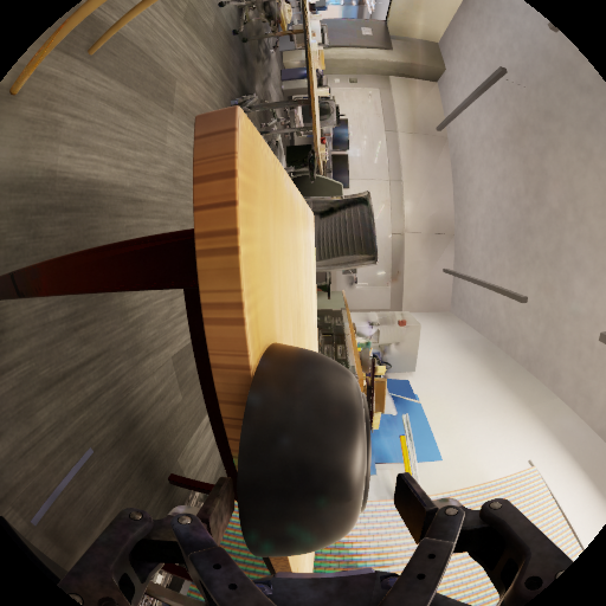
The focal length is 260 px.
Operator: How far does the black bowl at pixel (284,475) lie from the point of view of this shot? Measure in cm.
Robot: 10
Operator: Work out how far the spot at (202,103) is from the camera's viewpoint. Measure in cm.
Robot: 125
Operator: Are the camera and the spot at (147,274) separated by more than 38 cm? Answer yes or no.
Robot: No.
